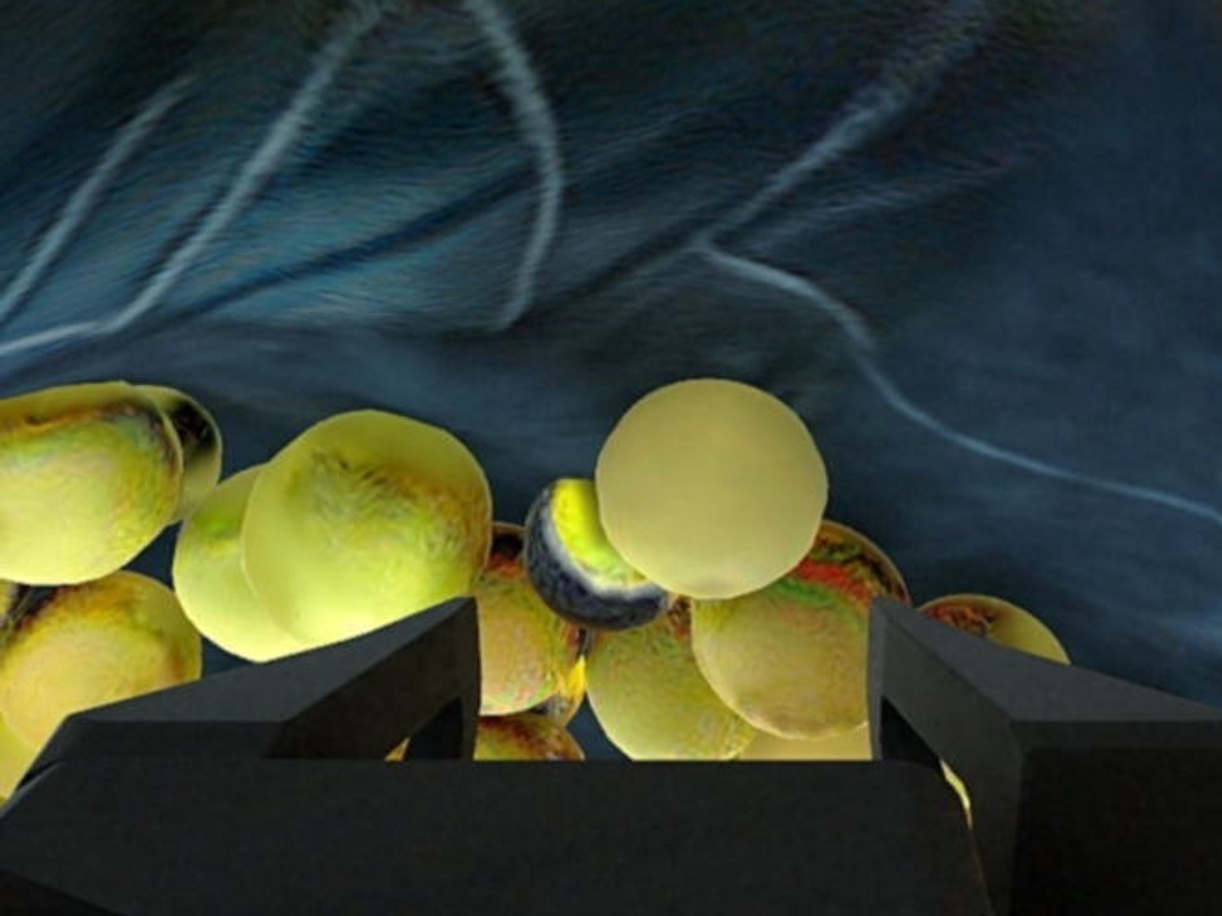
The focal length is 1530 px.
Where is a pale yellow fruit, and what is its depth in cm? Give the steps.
Pixel: (758, 480)
Edge pixels: (597, 489), (827, 489)
Size in pixels = 827 − 597 = 230 px
Actual size ≈ 3.1 cm
Depth = focal length × actual size / size in pixels = 1530 × 3.1 / 230 = 20.6 cm
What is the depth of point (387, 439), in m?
0.224
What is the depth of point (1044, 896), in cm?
11.9
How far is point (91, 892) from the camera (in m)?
0.103
